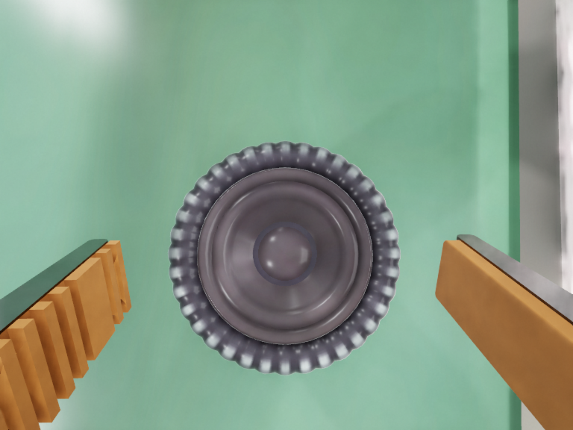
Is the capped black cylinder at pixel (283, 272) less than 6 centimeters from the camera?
no

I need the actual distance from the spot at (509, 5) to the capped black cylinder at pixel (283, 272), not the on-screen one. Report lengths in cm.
approx. 21.2 centimeters

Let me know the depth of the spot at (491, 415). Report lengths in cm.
approx. 16.4 centimeters

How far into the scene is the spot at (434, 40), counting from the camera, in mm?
approx. 187 millimeters

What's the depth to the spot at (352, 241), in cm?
approx. 8.5 centimeters

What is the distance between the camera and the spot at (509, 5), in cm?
approx. 19.0 centimeters

